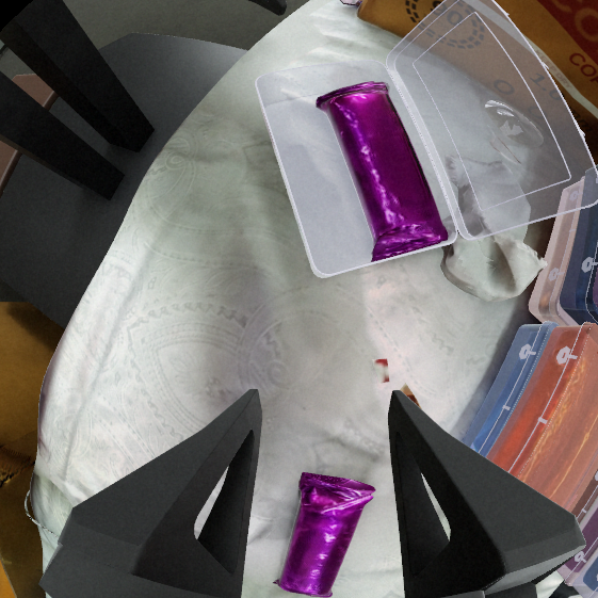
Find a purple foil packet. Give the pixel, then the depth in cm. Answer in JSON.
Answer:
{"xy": [339, 497], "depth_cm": 19.3}

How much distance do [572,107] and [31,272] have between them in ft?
2.602

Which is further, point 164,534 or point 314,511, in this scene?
point 314,511

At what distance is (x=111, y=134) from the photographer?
398 mm

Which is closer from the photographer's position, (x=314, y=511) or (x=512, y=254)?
(x=512, y=254)

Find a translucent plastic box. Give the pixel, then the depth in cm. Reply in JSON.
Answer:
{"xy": [526, 162], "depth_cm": 13.1}

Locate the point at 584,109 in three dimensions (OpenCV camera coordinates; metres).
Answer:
(0.230, -0.175, 0.146)

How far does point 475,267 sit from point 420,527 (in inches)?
6.76

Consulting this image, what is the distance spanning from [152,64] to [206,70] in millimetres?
131

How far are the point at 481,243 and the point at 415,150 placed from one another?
0.080 meters

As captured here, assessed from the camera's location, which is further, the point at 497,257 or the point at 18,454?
the point at 18,454

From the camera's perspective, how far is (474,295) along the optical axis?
21.3 centimetres

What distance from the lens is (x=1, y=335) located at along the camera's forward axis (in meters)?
0.425

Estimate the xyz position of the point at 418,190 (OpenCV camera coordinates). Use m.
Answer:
(0.076, -0.074, 0.185)

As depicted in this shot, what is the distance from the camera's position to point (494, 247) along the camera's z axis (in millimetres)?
175

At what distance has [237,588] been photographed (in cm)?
6.2

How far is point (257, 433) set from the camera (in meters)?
0.100

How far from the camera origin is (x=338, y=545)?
18.5 centimetres

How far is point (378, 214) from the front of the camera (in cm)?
18.7
